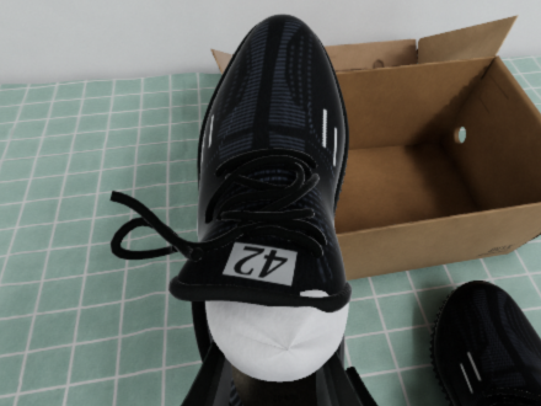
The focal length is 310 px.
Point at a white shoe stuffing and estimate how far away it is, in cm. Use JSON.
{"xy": [266, 350], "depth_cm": 9.0}
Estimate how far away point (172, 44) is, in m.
0.540
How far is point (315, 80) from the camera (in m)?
0.181
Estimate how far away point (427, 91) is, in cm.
39.7
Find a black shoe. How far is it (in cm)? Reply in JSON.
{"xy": [296, 164], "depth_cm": 14.4}
